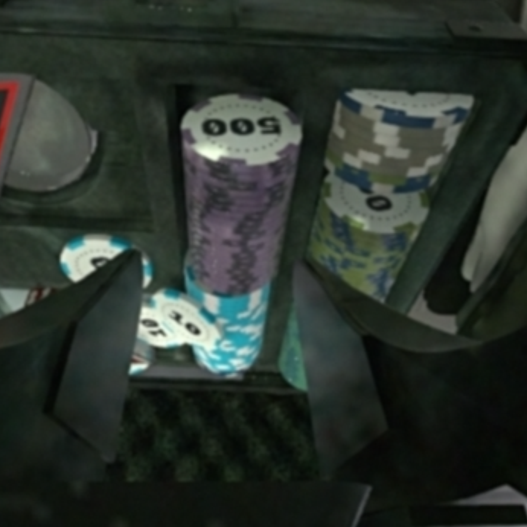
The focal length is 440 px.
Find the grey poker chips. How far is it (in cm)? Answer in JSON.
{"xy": [392, 145], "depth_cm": 12.4}
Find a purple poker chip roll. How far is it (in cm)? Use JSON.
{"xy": [227, 238], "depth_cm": 15.5}
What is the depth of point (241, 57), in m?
0.122
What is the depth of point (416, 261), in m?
0.189
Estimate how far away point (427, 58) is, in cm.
12.1
